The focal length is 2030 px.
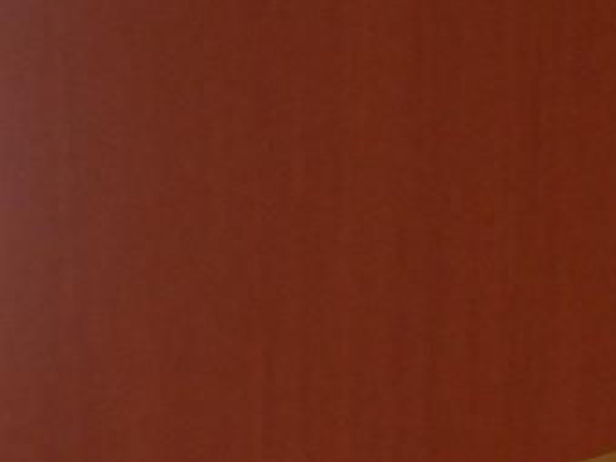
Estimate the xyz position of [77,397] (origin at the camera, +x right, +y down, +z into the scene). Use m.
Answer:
(-0.103, 0.075, 0.908)

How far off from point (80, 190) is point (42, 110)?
4.1cm

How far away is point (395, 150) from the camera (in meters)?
0.975

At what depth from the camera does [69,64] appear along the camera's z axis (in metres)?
0.865

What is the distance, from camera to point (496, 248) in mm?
1027

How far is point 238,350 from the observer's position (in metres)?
0.952

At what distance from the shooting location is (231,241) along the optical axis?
0.934 meters

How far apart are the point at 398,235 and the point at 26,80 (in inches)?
8.69

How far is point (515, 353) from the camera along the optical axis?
1053 millimetres

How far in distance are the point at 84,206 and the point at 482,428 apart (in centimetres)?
27.6

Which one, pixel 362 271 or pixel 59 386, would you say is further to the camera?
pixel 362 271

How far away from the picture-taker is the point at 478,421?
105.0cm

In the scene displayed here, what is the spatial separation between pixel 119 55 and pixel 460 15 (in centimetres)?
18.6

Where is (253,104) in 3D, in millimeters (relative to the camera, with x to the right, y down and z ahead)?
(-25, -57, 922)

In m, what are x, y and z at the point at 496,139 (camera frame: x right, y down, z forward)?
(0.094, -0.045, 1.009)

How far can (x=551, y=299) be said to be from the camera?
1057 mm

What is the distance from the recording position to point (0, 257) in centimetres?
86.9

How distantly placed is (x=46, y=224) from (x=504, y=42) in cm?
25.6

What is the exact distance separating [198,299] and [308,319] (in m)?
0.064
